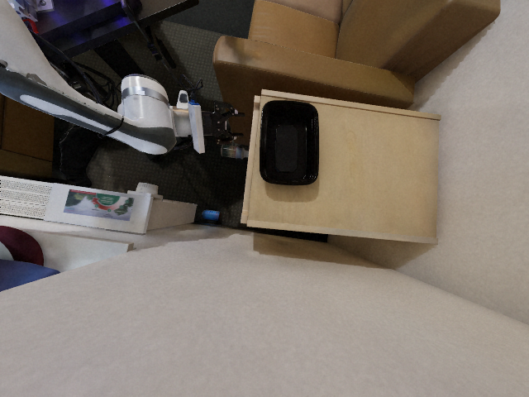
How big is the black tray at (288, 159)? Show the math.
Real span ≈ 22.4 cm
Edges: (289, 100), (289, 185)
Span in the image = 185 - 100 = 85 px
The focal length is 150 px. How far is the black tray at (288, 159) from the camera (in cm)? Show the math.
Depth = focal length × real span / span in the image = 150 × 22.4 / 85 = 39.5 cm
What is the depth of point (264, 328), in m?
0.174
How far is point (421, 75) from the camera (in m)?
0.538
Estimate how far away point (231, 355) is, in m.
0.137
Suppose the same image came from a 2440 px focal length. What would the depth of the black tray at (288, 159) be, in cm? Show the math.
Depth = focal length × real span / span in the image = 2440 × 22.4 / 85 = 643.0 cm
